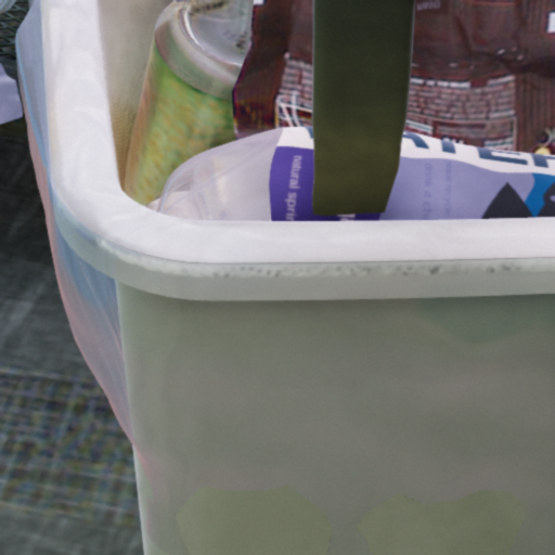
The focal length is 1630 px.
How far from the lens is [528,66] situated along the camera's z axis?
49.2 centimetres

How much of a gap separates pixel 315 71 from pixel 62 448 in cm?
51.0

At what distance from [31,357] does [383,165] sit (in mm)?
538

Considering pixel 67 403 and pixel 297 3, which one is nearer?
pixel 297 3

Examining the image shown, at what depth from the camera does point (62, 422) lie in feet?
2.795

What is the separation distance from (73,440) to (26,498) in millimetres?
45

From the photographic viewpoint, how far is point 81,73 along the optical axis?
1.329 feet

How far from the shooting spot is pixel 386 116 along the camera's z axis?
0.367m

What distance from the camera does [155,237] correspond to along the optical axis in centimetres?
35.6

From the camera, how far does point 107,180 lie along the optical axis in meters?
0.372

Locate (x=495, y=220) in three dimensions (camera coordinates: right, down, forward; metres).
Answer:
(0.049, -0.013, 0.365)

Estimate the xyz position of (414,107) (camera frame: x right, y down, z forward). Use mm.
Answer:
(42, -51, 494)

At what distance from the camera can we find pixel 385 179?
38.4 centimetres

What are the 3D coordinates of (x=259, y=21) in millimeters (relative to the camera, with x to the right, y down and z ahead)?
(-5, -78, 498)

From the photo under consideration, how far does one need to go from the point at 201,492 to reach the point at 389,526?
53mm

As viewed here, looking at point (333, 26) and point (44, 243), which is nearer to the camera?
point (333, 26)

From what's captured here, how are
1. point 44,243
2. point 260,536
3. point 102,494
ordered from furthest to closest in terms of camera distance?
point 44,243 → point 102,494 → point 260,536

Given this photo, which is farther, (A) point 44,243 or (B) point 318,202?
(A) point 44,243

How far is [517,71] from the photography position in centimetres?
49.3

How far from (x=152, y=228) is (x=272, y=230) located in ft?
0.087

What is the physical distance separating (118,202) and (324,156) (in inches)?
1.98

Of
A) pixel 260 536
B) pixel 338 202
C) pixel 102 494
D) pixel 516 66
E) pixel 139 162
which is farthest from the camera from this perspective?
pixel 102 494

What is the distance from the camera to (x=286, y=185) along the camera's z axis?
408mm
